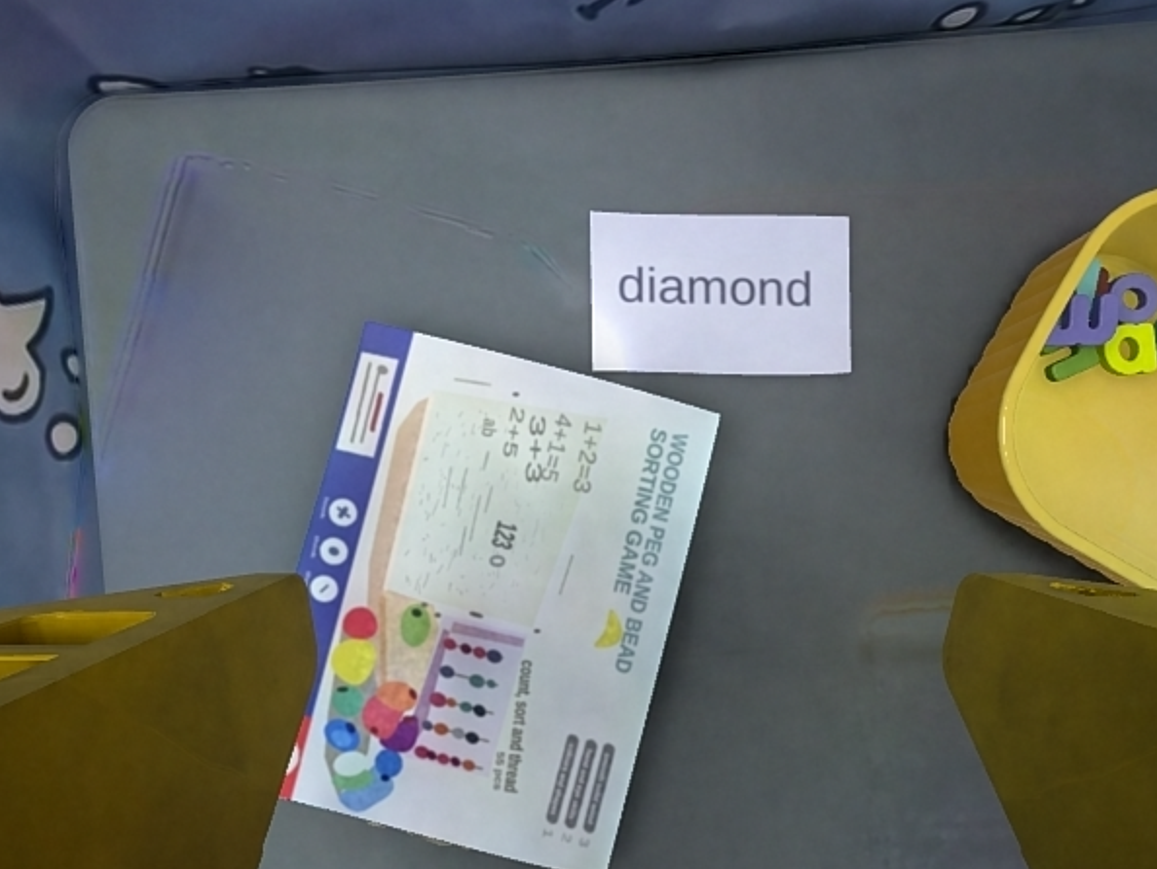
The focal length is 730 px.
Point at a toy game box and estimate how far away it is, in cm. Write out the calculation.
Position in the image: (495, 581)
Edges: (421, 839), (542, 364)
Span in pixels = √((542 - 421)² + (839 - 364)²) = 490 px
True span ≈ 21.4 cm
Distance = focal length · true span / span in pixels = 730 · 21.4 / 490 = 31.9 cm
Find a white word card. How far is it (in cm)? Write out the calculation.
Position in the image: (723, 301)
Edges: (592, 291), (848, 296)
Span in pixels = √((848 - 592)² + (296 - 291)²) = 256 px
True span ≈ 12.3 cm
Distance = focal length · true span / span in pixels = 730 · 12.3 / 256 = 35.1 cm
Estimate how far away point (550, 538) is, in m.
0.32
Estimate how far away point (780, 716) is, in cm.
35.4
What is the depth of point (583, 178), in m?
0.36
